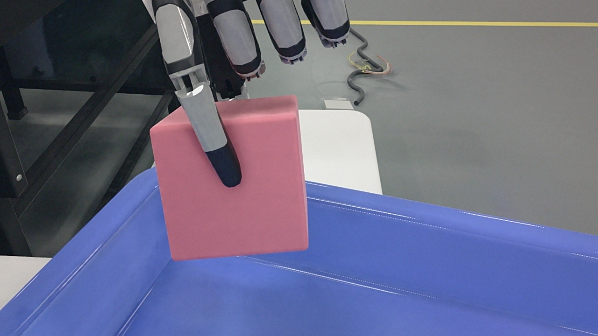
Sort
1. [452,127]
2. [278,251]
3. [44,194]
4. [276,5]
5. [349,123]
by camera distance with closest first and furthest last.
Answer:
[276,5], [278,251], [349,123], [44,194], [452,127]

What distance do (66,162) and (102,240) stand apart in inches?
64.80

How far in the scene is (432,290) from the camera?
0.961ft

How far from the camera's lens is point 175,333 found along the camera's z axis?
0.273 m

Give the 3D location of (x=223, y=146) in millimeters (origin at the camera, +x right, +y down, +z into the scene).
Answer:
(-29, -8, 203)

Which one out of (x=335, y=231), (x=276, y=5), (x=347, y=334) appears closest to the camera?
(x=276, y=5)

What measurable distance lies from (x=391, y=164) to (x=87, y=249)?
1573 millimetres

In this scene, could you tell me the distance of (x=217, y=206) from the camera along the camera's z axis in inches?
8.65

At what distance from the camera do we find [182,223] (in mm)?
222

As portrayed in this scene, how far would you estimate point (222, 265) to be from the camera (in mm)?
314

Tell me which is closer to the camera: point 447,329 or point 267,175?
point 267,175

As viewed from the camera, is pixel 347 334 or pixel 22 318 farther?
pixel 347 334

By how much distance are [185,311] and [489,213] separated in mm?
1428

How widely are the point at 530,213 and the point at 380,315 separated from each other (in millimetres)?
1436

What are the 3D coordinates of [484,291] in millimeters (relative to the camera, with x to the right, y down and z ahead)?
(99, 66, 284)

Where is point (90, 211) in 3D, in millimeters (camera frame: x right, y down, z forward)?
(-609, 128, 1553)

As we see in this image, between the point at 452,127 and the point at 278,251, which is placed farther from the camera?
the point at 452,127

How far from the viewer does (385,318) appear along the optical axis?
0.928 feet

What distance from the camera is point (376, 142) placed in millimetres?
1900

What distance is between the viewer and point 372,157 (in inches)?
51.95

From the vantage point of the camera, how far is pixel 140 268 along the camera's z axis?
0.957 ft

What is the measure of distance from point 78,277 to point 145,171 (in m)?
0.086

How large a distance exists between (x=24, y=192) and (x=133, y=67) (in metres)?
0.626
